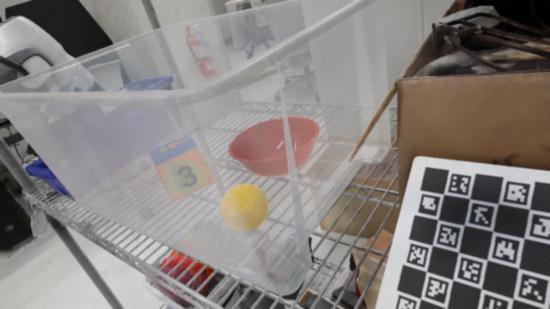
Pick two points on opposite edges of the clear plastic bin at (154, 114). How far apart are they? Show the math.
Physical size ≈ 53.7 cm
Edge pixels: (69, 192), (390, 126)
Size in the image = √((390 − 69)² + (192 − 126)²) = 328 px
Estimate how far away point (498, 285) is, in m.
0.24
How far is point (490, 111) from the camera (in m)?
0.26
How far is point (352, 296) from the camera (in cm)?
77.5
